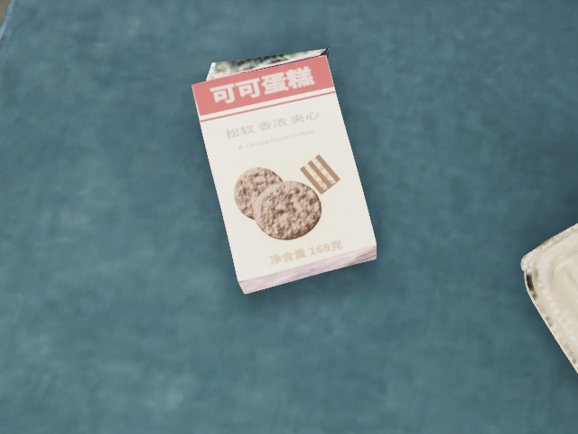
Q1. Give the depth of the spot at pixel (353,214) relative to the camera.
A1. Along the camera's viewing axis, the spot at pixel (353,214) is 0.603 m out.

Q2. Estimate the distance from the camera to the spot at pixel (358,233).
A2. From the lens, the spot at pixel (358,233) is about 0.600 m away.

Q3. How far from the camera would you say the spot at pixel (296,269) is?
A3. From where the picture was taken, the spot at pixel (296,269) is about 0.604 m away.

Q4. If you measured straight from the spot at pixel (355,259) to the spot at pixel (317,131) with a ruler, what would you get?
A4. Measured point to point, the spot at pixel (355,259) and the spot at pixel (317,131) are 0.097 m apart.

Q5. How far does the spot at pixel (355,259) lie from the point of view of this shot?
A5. The camera is separated from the spot at pixel (355,259) by 0.625 m.

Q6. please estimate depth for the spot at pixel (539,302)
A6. The distance between the lens and the spot at pixel (539,302) is 0.594 m.

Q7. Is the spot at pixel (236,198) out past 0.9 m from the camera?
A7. no

